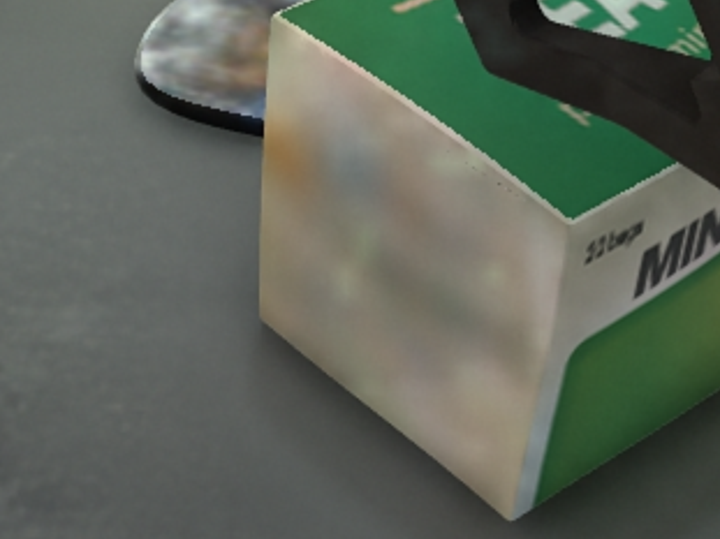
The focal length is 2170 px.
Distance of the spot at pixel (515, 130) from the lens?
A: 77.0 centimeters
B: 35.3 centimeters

B

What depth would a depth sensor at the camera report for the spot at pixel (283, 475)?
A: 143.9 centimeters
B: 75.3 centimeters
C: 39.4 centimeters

C

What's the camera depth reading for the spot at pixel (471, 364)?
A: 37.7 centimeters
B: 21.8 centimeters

A

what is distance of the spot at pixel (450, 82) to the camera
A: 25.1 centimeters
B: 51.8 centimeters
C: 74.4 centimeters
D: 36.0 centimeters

D

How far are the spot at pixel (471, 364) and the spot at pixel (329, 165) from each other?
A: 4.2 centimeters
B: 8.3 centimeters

A

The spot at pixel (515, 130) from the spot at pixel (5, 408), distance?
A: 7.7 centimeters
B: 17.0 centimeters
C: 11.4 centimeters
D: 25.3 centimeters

C

